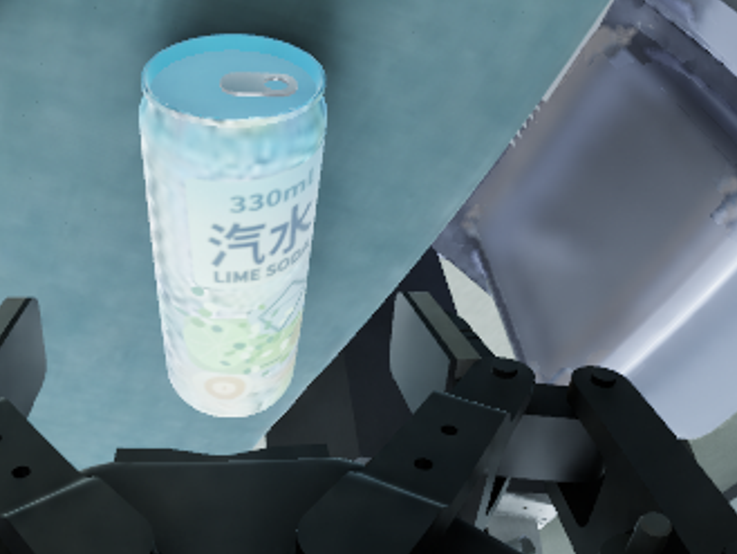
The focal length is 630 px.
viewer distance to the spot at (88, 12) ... 6.6 inches.
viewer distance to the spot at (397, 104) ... 8.5 inches.
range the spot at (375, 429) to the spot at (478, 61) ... 11.7 inches.
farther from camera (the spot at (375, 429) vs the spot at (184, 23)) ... The spot at (375, 429).
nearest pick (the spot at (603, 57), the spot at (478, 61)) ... The spot at (478, 61).
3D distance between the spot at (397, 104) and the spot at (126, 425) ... 9.7 inches.
